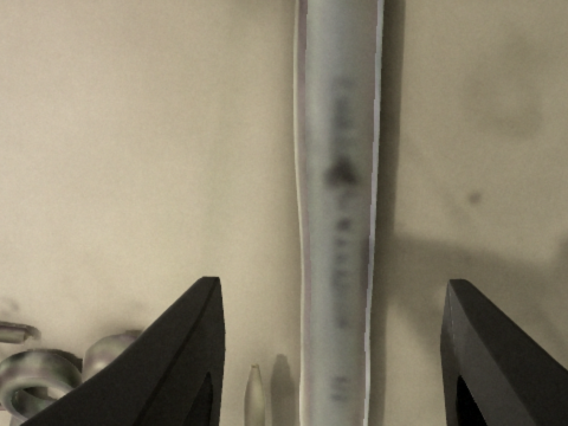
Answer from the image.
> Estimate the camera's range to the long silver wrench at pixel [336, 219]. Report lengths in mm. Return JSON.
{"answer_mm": 157}
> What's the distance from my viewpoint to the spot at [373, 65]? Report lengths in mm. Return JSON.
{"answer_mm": 137}
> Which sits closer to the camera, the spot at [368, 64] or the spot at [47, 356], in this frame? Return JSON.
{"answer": "spot at [368, 64]"}
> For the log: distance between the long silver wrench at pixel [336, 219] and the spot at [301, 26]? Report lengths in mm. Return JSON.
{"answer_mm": 42}
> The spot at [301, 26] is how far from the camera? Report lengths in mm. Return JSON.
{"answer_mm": 134}
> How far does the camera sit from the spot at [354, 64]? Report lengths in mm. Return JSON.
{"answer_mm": 137}
